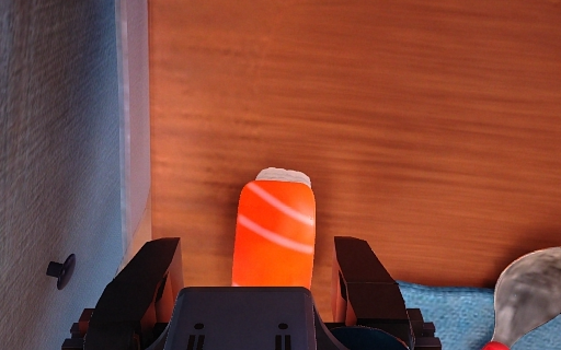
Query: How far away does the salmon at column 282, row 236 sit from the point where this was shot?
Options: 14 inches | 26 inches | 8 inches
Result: 8 inches
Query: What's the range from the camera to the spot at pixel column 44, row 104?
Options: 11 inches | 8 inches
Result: 11 inches
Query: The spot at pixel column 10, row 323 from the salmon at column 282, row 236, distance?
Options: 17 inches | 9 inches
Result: 9 inches
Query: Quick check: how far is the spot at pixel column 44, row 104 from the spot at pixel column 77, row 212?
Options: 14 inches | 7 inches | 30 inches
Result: 7 inches
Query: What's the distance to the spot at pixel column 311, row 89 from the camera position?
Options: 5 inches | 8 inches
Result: 8 inches
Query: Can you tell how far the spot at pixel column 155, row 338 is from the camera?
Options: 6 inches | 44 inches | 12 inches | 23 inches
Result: 6 inches
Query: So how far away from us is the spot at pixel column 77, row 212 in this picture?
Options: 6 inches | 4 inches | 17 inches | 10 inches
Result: 17 inches
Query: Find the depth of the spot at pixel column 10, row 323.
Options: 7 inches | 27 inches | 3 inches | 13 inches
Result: 13 inches
